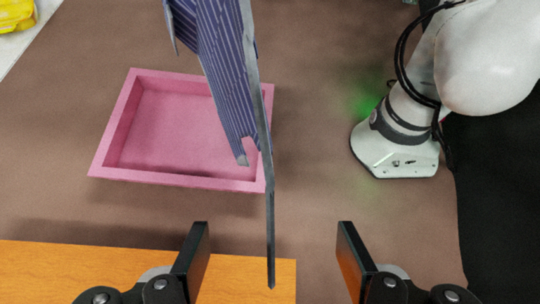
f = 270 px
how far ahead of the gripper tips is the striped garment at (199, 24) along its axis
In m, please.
0.301
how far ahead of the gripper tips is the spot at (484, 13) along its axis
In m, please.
0.236
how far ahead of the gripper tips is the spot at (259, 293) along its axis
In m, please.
0.229
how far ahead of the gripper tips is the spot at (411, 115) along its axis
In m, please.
0.361
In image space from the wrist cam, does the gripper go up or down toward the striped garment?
up
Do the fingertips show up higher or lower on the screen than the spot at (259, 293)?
higher
